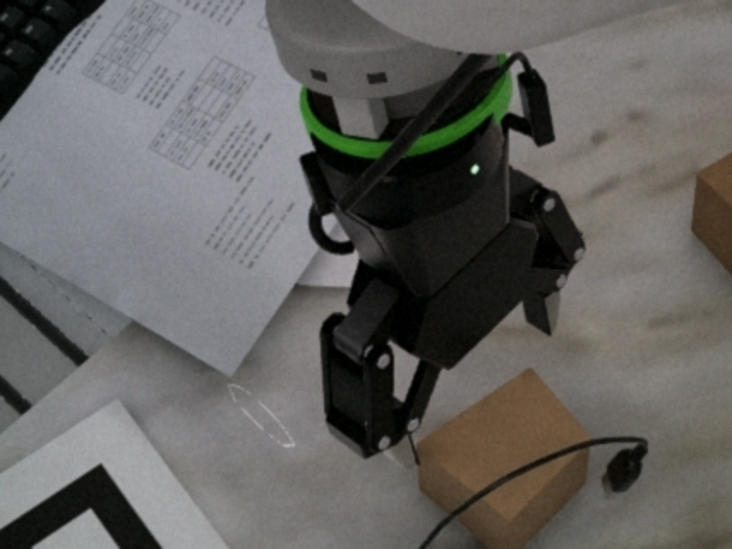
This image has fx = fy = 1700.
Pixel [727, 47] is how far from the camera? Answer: approximately 1004mm
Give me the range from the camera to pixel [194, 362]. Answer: approximately 908mm
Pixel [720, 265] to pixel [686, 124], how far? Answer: approximately 96mm
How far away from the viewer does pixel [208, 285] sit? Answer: approximately 913mm
